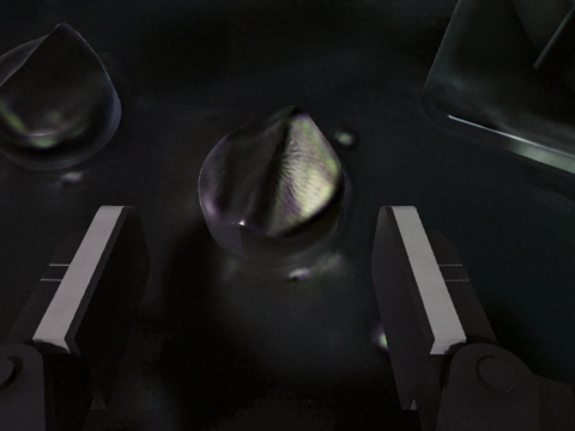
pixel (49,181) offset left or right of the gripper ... left: 7.7 cm
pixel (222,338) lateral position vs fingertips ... left: 1.3 cm
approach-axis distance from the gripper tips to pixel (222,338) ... 0.6 cm
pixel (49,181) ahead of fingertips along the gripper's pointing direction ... 5.7 cm
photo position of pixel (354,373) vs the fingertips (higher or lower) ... lower
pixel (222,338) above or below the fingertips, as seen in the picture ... below
